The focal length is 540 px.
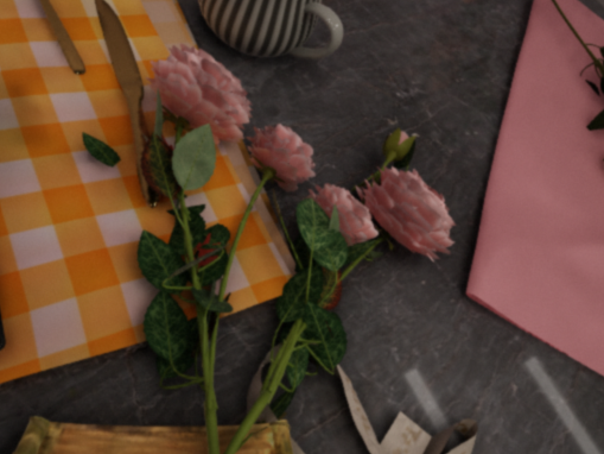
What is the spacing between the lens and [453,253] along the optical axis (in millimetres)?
444

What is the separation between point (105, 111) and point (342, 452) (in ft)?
0.931

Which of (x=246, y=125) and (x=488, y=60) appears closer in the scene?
(x=246, y=125)

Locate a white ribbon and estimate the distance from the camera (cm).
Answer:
(412, 437), 34.0 cm

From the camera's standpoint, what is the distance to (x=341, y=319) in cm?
37.5

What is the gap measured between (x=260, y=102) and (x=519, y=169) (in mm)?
252

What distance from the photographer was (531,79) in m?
0.609

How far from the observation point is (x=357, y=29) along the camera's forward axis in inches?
22.35

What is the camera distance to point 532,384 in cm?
40.2

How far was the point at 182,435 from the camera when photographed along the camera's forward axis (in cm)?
28.6

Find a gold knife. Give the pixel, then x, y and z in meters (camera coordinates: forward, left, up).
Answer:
(131, 84), at (0.410, 0.130, 0.108)

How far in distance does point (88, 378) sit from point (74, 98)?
0.669 ft

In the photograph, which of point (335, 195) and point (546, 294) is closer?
point (335, 195)

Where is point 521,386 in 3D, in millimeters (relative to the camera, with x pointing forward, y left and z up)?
(397, -159, -116)

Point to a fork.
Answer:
(72, 61)

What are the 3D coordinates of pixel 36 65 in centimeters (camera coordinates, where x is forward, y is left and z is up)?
(39.2, 19.4, 11.7)

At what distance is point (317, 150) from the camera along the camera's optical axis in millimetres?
453

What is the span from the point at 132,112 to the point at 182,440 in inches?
9.17

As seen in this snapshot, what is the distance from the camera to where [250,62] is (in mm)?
483

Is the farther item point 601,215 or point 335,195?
point 601,215
